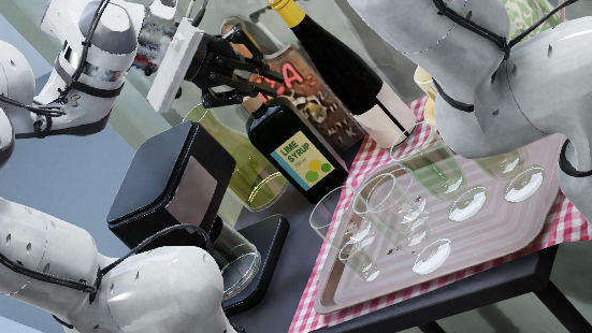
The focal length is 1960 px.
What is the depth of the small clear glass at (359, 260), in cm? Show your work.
Actual size ≈ 6.5 cm
Endpoints: (344, 245), (376, 277)
Size in pixels = sqrt((376 - 344)^2 + (277 - 245)^2) = 45 px
Distance = focal length * actual size / size in pixels = 1960 * 6.5 / 45 = 283.1 cm
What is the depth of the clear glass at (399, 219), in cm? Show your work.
Actual size ≈ 15.4 cm
Endpoints: (365, 184), (442, 264)
Size in pixels = sqrt((442 - 365)^2 + (264 - 184)^2) = 111 px
Distance = focal length * actual size / size in pixels = 1960 * 15.4 / 111 = 271.9 cm
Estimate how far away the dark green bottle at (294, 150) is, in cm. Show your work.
Actual size ≈ 8.9 cm
Endpoints: (275, 168), (316, 131)
Size in pixels = sqrt((316 - 275)^2 + (168 - 131)^2) = 55 px
Distance = focal length * actual size / size in pixels = 1960 * 8.9 / 55 = 317.2 cm
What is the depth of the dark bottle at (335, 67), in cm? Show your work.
Actual size ≈ 6.4 cm
Endpoints: (323, 79), (353, 51)
Size in pixels = sqrt((353 - 323)^2 + (79 - 51)^2) = 41 px
Distance = focal length * actual size / size in pixels = 1960 * 6.4 / 41 = 306.0 cm
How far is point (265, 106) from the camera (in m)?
3.078
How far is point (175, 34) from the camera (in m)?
2.703
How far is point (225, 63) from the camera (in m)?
2.787
